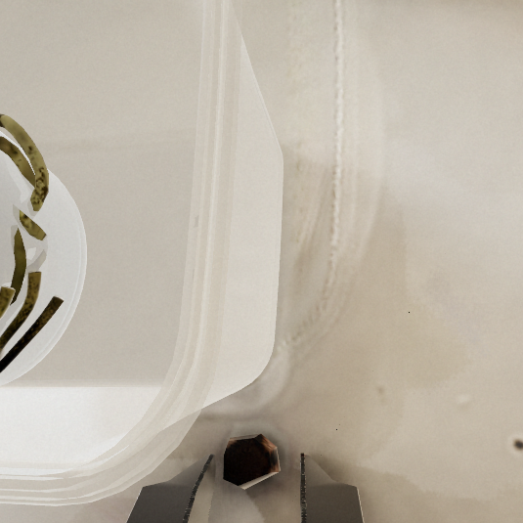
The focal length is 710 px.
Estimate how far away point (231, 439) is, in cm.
20.3
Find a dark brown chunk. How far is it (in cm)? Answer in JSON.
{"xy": [240, 462], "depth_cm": 19.9}
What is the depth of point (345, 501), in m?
0.16
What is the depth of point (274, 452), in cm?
20.1
